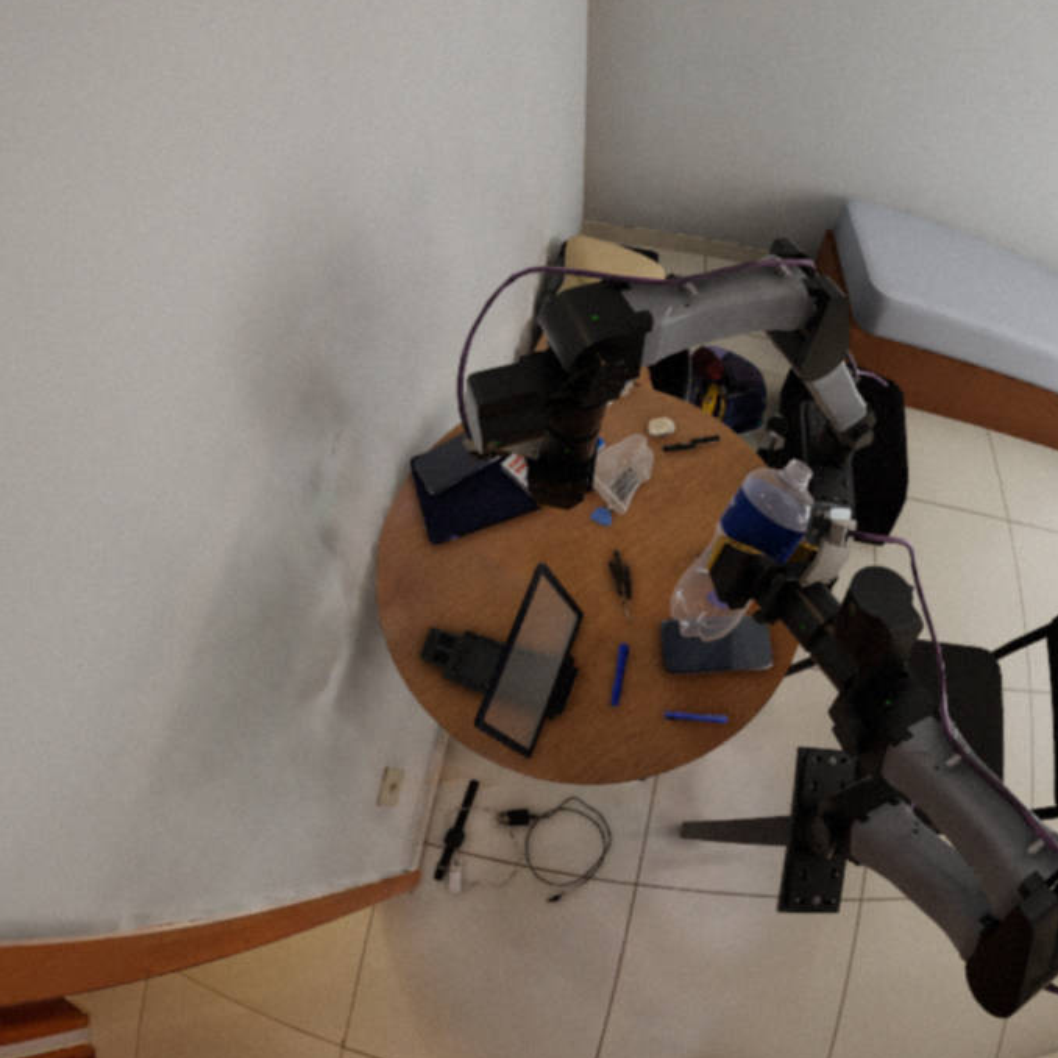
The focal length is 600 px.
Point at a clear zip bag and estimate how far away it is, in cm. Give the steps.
Pixel: (623, 481)
Opposite edges: (601, 453), (641, 482)
Apparent size = √((641 − 601)² + (482 − 453)²) = 49 px
Actual size ≈ 7.0 cm
Depth = focal length × actual size / apparent size = 600 × 7.0 / 49 = 85.7 cm
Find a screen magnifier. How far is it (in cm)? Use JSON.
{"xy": [532, 673], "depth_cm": 64.2}
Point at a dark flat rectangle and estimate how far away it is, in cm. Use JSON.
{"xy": [486, 500], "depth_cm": 83.1}
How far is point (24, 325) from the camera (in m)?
0.224
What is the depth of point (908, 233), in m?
1.735
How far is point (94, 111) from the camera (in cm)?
21.7
